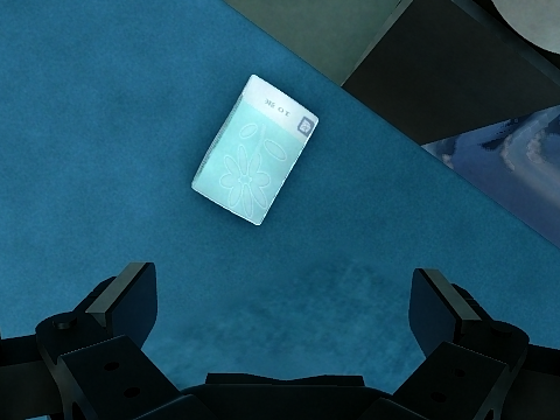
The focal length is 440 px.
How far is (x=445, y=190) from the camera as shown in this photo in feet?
1.02

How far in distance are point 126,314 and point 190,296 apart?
18.6 cm

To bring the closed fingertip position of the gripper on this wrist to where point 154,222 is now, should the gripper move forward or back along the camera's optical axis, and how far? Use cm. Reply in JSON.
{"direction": "forward", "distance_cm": 14.5}

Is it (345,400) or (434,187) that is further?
(434,187)

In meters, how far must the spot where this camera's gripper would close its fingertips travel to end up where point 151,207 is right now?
0.17

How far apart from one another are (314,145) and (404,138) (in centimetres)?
6.5

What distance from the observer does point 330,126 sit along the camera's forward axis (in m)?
0.30

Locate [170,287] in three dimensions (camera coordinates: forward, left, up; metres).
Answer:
(0.301, 0.074, -0.053)

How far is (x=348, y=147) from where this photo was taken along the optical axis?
306 mm

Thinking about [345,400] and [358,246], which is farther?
[358,246]

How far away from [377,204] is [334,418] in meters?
0.24

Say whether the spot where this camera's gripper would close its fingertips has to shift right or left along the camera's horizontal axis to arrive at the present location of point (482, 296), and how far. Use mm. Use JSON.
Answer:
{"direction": "right", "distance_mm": 146}

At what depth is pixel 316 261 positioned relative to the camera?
30.7cm

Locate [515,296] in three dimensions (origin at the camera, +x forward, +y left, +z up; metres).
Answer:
(0.318, -0.173, -0.064)

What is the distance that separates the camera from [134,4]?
294mm

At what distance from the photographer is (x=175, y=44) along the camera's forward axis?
29.6 cm

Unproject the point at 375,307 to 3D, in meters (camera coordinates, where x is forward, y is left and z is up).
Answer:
(0.311, -0.068, -0.069)

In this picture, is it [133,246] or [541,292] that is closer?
[133,246]

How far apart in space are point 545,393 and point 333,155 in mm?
225

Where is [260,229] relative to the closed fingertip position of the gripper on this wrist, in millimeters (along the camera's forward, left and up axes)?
(150, 15, 13)

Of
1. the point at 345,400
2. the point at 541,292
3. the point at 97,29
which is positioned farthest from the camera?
the point at 541,292

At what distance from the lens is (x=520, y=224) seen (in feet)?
1.04

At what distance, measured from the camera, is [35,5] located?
290 mm

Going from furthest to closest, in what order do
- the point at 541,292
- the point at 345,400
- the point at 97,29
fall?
the point at 541,292 > the point at 97,29 > the point at 345,400

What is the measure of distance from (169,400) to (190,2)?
285mm

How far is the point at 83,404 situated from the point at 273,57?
0.27 metres

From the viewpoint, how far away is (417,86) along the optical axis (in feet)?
1.52
